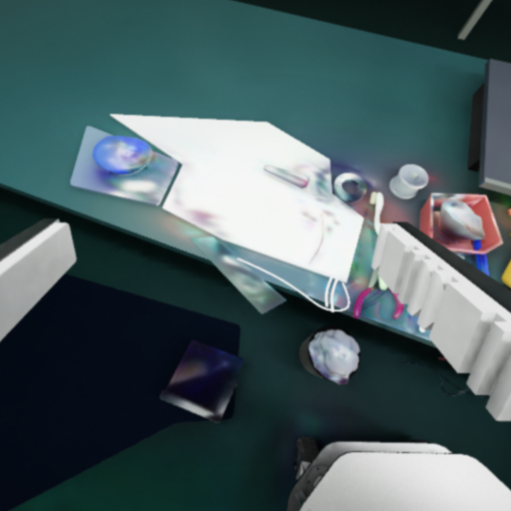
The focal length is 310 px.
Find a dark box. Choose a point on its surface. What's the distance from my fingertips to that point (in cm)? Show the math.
Where the fingertips would meet: at (225, 243), depth ≈ 7.9 cm
Dark box: at (188, 387), depth ≈ 107.0 cm
Forward = object depth - fingertip depth = 107.0 - 7.9 = 99.1 cm
Right of the fingertips ≈ -15.1 cm
Down from the fingertips ≈ 53.7 cm
Straight-line distance = √(forward² + right² + down²) = √(99.1² + (-15.1)² + 53.7²) = 113.7 cm
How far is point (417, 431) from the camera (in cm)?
109.8
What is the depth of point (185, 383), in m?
1.076
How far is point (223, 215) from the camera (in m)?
0.655
